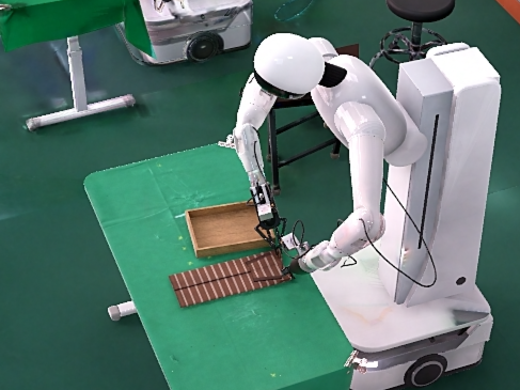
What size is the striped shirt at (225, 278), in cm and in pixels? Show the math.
Physical size ≈ 38.4 cm
Endpoints: (175, 292), (282, 263)
Size in pixels = √((282 - 175)² + (292 - 263)²) = 111 px
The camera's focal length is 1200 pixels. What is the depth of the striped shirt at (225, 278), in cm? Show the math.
Distance from the camera = focal length · physical size / size in pixels = 1200 · 38.4 / 111 = 415.1 cm
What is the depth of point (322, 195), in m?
5.445
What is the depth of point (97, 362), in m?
4.656
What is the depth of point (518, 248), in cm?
525.4
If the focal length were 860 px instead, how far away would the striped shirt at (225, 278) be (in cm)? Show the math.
Distance from the camera = focal length · physical size / size in pixels = 860 · 38.4 / 111 = 297.5 cm
